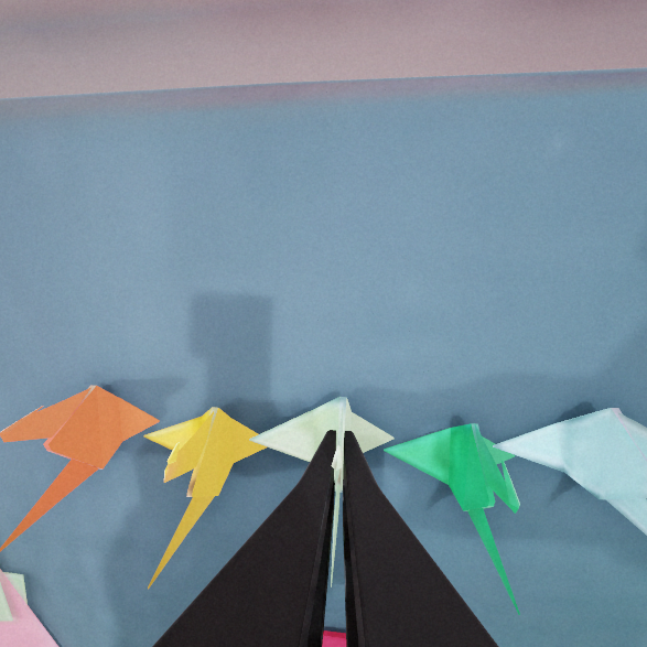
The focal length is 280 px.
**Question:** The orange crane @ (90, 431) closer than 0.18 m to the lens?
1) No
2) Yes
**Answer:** 2)

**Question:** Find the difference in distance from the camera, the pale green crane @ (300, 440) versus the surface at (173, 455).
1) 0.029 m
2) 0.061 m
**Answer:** 1)

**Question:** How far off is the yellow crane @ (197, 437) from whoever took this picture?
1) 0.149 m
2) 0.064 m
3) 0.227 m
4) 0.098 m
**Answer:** 4)

